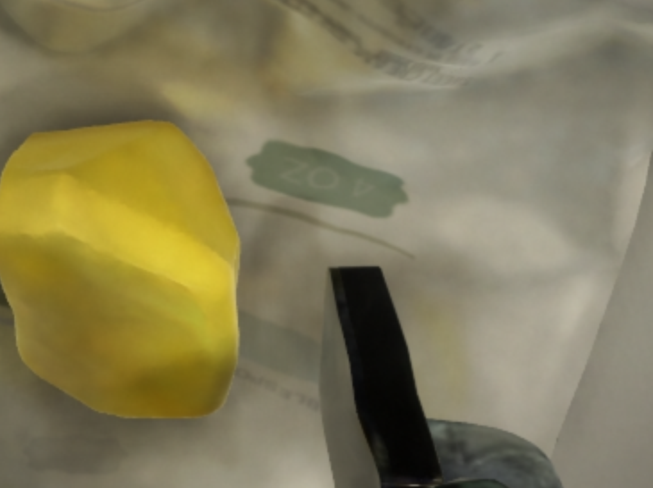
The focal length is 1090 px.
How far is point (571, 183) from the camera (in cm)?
15.4
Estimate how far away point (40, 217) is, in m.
0.124
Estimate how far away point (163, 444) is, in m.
0.175
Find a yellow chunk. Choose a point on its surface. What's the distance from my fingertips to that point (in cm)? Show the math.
Where the fingertips would meet: at (135, 312), depth ≈ 14.1 cm
Yellow chunk: at (102, 244), depth ≈ 12.5 cm
Ahead = object depth − fingertip depth = 12.5 − 14.1 = -1.6 cm
Right of the fingertips ≈ -0.3 cm
Down from the fingertips ≈ -1.0 cm
Total distance = √(ahead² + right² + down²) = √((-1.6)² + (-0.3)² + (-1.0)²) = 1.9 cm
